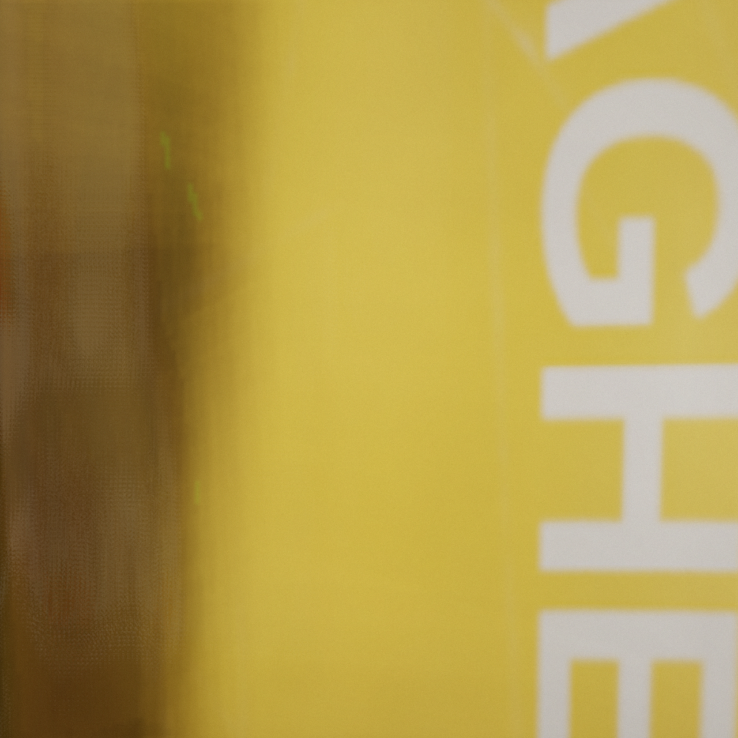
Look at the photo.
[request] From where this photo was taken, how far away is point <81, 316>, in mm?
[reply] Estimated at 60 millimeters.
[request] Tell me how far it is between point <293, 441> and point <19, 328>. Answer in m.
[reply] Estimated: 0.022 meters.
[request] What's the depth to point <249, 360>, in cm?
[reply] I'd say 5.8 centimeters.
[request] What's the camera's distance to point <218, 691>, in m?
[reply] 0.060 meters from the camera.
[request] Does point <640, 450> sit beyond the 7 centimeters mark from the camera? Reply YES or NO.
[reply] NO
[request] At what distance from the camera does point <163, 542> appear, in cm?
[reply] Its depth is about 6.0 centimeters.
